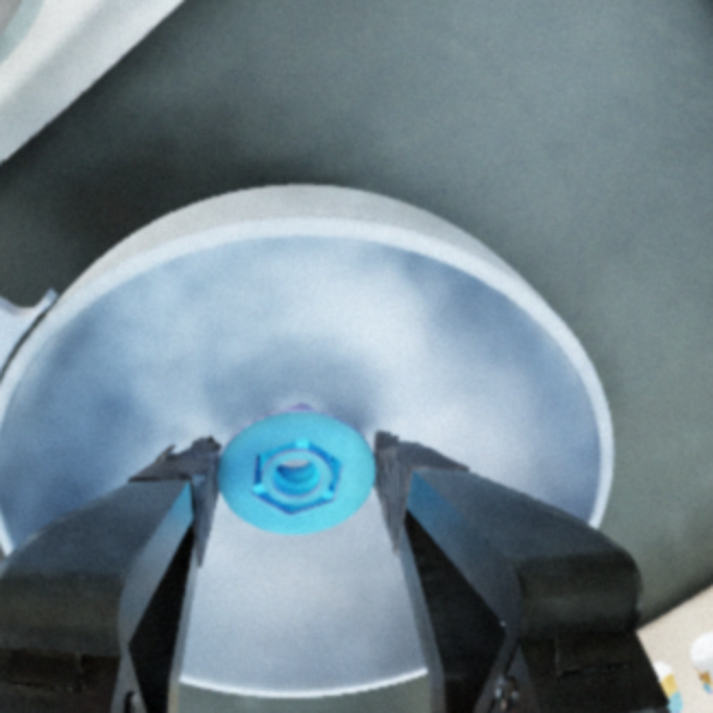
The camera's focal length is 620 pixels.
Question: what is distance of the blue disc near (339, 493) to the camera
Report lengths in inches. Round it. Reply in plain English.
Answer: I'd estimate 6 in.

Question: Depth estimate for the spot at pixel (238, 306), please. Report lengths in inches. Round it. Reply in plain English.
Answer: It's about 5 in away.

Question: Pick the nearer of the spot at pixel (16, 51) and the spot at pixel (626, 711). Reply in plain English.
Answer: The spot at pixel (626, 711) is in front.

Question: What depth does the camera see the spot at pixel (587, 225) at? Report lengths in inches. Round it. Reply in plain English.
Answer: Somewhere near 6 in.

